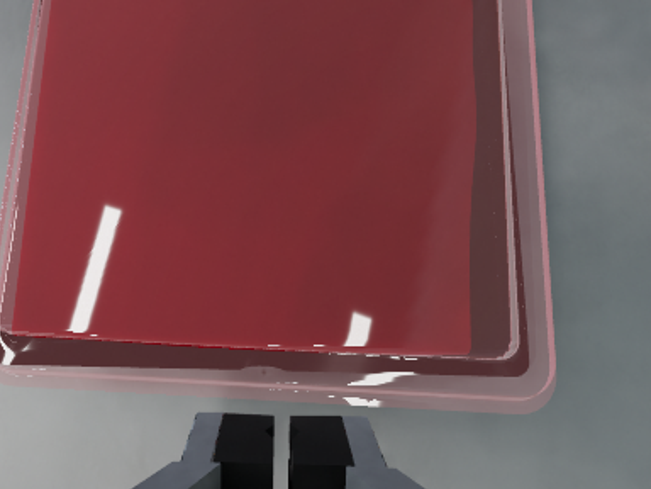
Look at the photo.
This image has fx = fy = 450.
How far is it from the red rectangular slab @ (205, 219) over to the spot at pixel (609, 350) (centimetres)?
15.9 centimetres.
Distance from camera: which is greater, the spot at pixel (577, 46) or the red rectangular slab @ (205, 219)?
The spot at pixel (577, 46).
What distance is the spot at pixel (202, 455) from the camera at (centimetres)?
6.9 centimetres.
